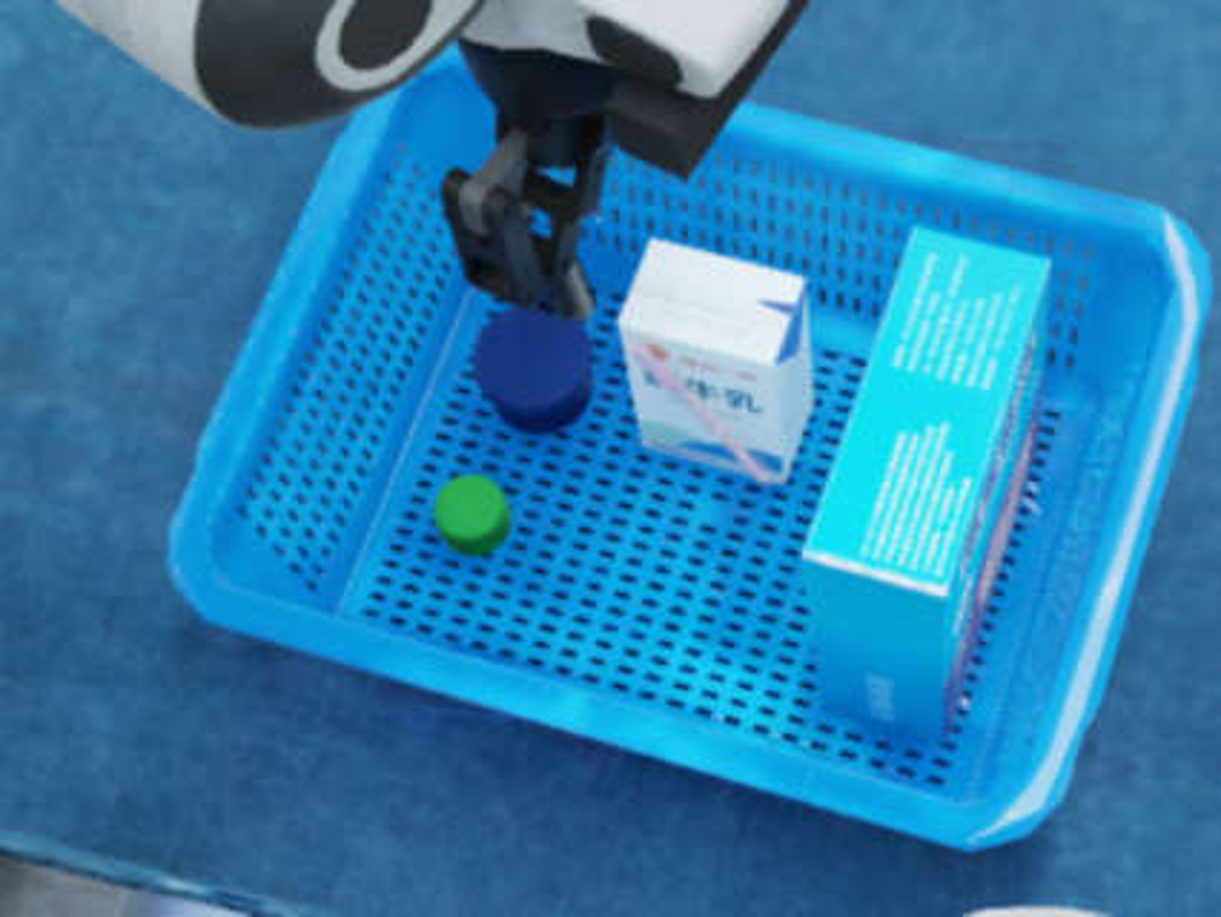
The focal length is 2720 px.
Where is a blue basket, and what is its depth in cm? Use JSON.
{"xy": [1119, 488], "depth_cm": 100.1}
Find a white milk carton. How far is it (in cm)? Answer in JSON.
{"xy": [715, 408], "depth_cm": 107.1}
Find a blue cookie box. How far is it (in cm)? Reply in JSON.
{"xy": [958, 431], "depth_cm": 94.9}
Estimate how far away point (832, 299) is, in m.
1.138
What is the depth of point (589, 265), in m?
1.169
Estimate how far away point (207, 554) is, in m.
1.015
